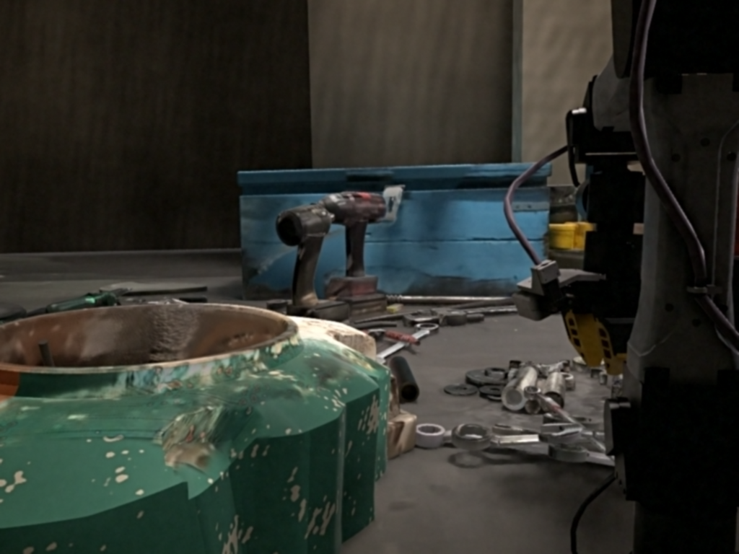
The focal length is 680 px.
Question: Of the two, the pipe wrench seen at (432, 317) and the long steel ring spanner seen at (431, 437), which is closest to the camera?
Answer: the long steel ring spanner

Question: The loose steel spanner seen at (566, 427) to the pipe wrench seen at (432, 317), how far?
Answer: 729 mm

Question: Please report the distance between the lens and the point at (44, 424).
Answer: 438 mm

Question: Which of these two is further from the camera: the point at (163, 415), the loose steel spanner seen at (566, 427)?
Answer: the loose steel spanner seen at (566, 427)

